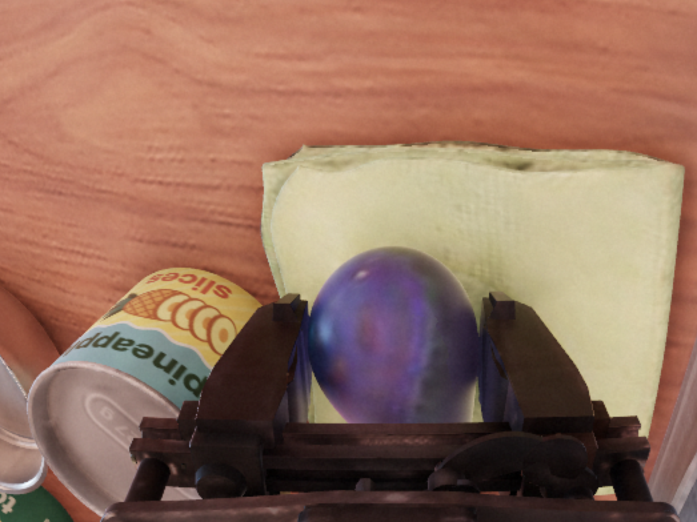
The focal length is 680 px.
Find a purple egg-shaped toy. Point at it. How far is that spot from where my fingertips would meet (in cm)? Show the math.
Where the fingertips would meet: at (394, 338), depth: about 16.6 cm
Purple egg-shaped toy: at (408, 368), depth: about 14.3 cm
Forward = object depth - fingertip depth = 14.3 - 16.6 = -2.3 cm
Right of the fingertips: about 0.3 cm
Down from the fingertips: about 0.4 cm
Distance = sqrt(forward^2 + right^2 + down^2) = sqrt((-2.3)^2 + 0.3^2 + 0.4^2) = 2.4 cm
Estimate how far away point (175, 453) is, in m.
0.120
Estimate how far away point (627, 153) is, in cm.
16.1
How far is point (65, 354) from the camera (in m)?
0.166
